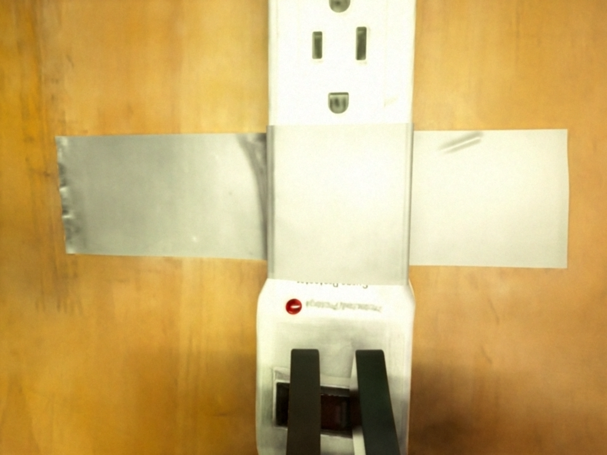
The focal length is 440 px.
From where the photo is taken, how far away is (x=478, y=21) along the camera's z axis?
14.7 cm

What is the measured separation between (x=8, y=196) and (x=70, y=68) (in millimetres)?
59

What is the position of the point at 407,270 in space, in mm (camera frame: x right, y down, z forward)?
(31, 13, 134)

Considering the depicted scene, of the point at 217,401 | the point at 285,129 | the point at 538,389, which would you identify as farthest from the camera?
the point at 217,401

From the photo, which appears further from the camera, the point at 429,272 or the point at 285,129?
the point at 429,272

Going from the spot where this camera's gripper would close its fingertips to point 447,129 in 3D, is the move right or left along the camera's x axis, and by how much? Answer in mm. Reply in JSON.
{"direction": "right", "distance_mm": 41}

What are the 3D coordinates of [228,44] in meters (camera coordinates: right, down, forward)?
(-0.027, -0.066, 0.161)

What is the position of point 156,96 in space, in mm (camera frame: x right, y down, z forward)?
(-55, -49, 167)

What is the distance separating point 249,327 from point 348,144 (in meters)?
0.084

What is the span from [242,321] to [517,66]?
13.3 cm

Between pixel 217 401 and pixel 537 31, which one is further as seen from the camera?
pixel 217 401

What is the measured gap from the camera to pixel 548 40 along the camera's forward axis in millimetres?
144

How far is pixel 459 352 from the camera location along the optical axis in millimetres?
162

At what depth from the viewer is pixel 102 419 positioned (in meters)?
0.189

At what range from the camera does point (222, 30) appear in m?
0.160

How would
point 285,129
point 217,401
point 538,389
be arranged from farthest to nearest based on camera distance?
point 217,401
point 538,389
point 285,129

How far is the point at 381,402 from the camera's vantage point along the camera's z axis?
3.98 inches

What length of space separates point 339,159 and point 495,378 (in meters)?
0.099

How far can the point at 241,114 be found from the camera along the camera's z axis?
16.3cm

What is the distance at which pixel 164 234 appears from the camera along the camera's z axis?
0.570ft

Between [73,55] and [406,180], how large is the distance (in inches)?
5.33

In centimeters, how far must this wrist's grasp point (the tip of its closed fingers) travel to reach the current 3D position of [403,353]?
2.8

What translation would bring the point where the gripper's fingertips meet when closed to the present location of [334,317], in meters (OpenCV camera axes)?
(0.001, -0.010, 0.019)

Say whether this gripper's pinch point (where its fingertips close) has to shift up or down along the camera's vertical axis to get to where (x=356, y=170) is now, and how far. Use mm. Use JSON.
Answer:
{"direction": "up", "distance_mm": 55}

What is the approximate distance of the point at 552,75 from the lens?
0.145 metres

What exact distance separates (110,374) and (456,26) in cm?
18.8

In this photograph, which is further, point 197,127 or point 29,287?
point 29,287
